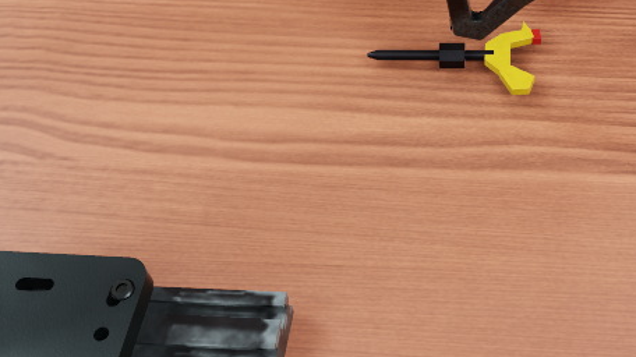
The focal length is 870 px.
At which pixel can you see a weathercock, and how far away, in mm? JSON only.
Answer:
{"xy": [505, 71], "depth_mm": 453}

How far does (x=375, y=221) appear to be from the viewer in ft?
1.389

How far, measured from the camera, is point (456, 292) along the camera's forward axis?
1.288ft

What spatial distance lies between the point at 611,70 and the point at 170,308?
0.257m

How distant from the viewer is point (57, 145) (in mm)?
486

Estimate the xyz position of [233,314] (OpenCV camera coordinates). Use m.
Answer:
(-0.035, 0.059, 0.392)

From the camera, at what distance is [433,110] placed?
0.458 metres

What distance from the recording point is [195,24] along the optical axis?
0.527m

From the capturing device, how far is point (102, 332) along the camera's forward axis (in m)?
0.367

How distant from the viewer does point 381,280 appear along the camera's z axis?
0.403 metres

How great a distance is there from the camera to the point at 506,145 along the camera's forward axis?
0.437 metres

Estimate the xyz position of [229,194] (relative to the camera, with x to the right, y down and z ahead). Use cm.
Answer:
(-4.3, 0.8, 44.8)
